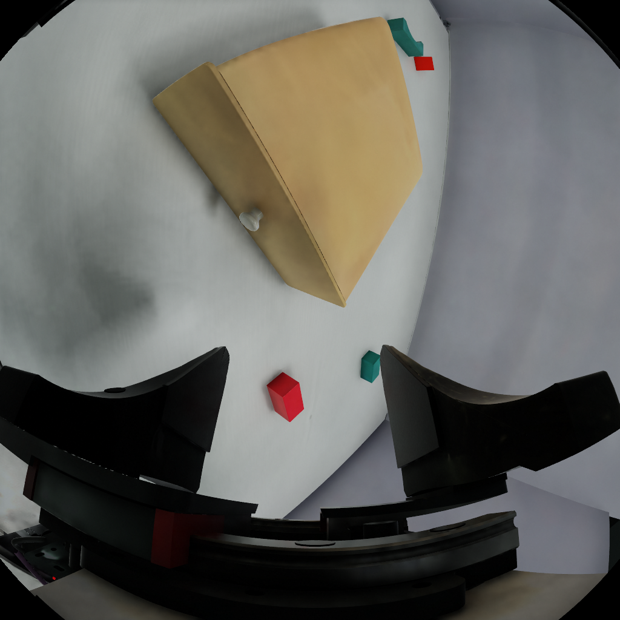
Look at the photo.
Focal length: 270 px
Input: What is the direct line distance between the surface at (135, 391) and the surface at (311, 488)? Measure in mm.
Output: 585 mm
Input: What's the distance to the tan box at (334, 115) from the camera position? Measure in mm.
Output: 133 mm
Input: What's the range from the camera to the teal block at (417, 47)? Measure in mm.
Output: 239 mm
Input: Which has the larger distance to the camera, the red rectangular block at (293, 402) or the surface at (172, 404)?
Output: the red rectangular block at (293, 402)
